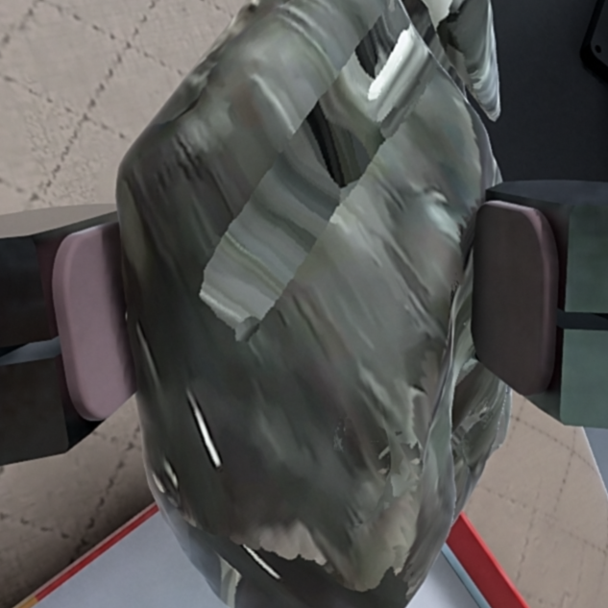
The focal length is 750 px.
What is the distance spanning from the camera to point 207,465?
0.128 meters

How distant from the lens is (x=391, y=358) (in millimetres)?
130

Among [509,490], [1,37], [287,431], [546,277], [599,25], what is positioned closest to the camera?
[546,277]

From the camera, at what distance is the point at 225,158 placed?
11.0 centimetres

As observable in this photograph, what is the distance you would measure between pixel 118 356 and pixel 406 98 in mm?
64

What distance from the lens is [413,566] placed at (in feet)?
0.434

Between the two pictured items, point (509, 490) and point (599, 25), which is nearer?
point (509, 490)

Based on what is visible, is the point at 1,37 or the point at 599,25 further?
the point at 599,25

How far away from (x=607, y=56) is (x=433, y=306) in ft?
1.786

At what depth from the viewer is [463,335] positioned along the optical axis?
14.0 cm

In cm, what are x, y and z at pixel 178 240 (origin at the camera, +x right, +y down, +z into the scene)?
(-1.9, -0.9, 11.3)

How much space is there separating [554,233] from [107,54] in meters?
0.223

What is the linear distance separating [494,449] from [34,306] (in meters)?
0.125

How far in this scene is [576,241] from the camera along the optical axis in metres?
0.105

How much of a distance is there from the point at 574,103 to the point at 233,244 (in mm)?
534

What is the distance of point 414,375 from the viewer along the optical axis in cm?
12.9

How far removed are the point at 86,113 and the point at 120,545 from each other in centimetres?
15.2

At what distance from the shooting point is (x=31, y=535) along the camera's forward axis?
237 millimetres

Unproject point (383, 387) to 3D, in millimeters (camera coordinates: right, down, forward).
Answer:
(14, 15, 130)

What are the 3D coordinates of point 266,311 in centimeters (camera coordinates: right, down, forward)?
(-0.6, 0.1, 12.6)

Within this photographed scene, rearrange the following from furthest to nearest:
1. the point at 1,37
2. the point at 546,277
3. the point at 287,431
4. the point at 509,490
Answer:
the point at 509,490
the point at 1,37
the point at 287,431
the point at 546,277

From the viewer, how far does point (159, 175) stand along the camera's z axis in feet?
0.370
